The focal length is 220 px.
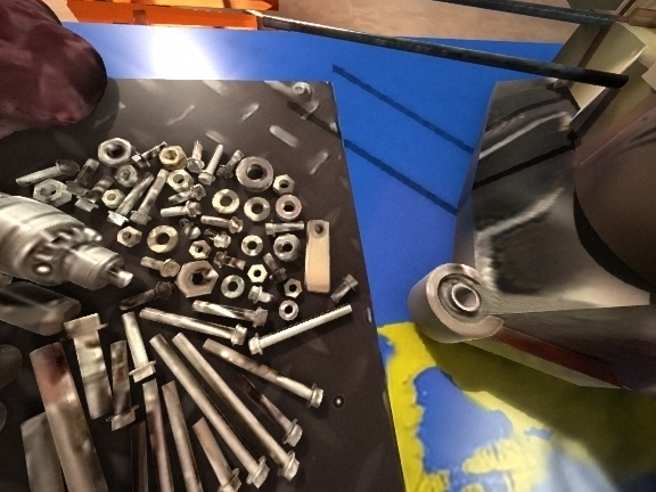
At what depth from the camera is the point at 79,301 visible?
4.44 inches

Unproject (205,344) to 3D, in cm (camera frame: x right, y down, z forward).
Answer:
(-6.7, 5.2, 11.6)

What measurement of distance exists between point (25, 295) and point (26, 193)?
0.229 feet

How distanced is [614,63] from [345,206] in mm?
160

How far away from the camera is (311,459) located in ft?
0.40

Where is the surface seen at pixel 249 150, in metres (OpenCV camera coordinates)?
(-0.058, -0.069, 0.150)

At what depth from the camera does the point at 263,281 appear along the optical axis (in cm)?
13.4

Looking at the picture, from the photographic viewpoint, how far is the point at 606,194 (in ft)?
0.33

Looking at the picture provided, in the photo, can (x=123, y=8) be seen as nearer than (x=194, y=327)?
No

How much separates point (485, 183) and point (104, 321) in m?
0.24

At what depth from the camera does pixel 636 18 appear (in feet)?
0.40

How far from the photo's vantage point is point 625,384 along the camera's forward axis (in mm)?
123

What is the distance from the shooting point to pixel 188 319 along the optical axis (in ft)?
0.38

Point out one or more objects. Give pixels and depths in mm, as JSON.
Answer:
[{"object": "medium bolt", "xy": [130, 326], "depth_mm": 110}, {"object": "thick metal ring", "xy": [246, 183], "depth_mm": 137}, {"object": "stepped metal cylinder", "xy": [67, 254], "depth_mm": 94}]

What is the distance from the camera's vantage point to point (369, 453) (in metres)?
0.13

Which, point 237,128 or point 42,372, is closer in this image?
point 42,372
